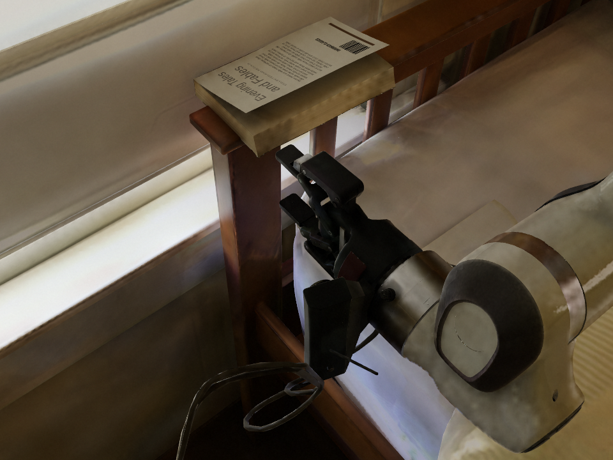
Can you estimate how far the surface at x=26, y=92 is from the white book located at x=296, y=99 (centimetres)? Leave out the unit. 26.9
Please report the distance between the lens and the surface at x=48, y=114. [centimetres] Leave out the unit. 68.9
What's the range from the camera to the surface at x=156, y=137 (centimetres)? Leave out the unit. 80.8
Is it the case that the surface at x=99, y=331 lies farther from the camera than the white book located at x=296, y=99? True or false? True.
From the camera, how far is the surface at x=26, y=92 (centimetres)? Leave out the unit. 65.8
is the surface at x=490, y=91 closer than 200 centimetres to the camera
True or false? True.
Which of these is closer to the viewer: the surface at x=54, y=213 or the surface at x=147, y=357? surface at x=54, y=213
